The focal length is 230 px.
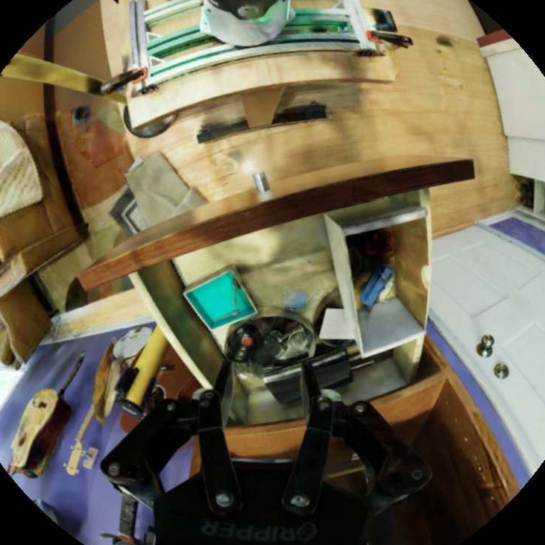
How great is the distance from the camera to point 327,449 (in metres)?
0.072

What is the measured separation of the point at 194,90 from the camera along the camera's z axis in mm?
353

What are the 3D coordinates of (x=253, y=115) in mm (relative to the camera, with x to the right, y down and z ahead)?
(-65, -548, 675)

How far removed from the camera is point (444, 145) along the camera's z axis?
1.019 metres

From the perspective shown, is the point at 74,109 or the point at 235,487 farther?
the point at 74,109

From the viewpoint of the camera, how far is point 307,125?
3.310ft

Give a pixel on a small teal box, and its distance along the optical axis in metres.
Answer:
[213,295], 0.290 metres

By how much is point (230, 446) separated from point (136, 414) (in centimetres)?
26.0

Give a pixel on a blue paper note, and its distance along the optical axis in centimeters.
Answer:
(294,300), 29.8 centimeters

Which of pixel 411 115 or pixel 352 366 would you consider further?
pixel 411 115

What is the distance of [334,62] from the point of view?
334 mm

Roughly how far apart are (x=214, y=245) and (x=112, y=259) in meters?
0.130

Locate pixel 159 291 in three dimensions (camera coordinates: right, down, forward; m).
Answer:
(-0.121, 0.020, 0.225)

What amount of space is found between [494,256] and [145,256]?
161.1 centimetres

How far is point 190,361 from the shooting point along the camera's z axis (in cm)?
24.6

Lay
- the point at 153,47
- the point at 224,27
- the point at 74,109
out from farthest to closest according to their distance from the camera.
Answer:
1. the point at 74,109
2. the point at 153,47
3. the point at 224,27

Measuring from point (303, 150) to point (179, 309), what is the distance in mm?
1091

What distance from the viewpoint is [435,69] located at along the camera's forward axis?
778 mm

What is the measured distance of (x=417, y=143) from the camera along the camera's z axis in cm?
102.9
